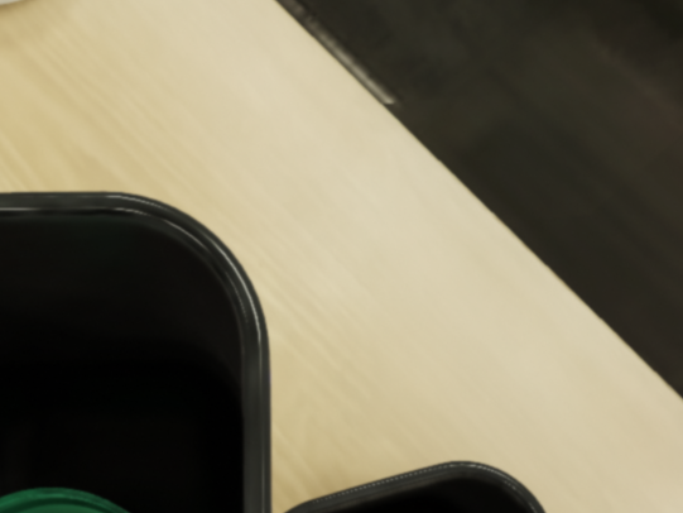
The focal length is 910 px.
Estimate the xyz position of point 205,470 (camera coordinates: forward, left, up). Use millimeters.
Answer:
(329, 51, -80)

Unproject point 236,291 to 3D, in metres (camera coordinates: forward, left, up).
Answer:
(0.184, 0.022, -0.007)

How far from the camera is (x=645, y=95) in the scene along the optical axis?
143.7cm

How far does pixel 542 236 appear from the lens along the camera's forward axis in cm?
136.7

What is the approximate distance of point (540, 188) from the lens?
138.9cm

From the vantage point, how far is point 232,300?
0.186 m

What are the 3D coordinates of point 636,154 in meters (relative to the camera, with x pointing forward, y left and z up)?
(1.408, -0.430, 0.147)

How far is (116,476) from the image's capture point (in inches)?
12.89

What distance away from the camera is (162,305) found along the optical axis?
0.829 ft

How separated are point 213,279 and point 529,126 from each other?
1.273 meters

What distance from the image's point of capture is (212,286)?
20.4 centimetres

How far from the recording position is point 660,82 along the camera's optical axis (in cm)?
144.3

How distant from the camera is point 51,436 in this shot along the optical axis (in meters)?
0.330

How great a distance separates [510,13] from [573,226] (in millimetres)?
356
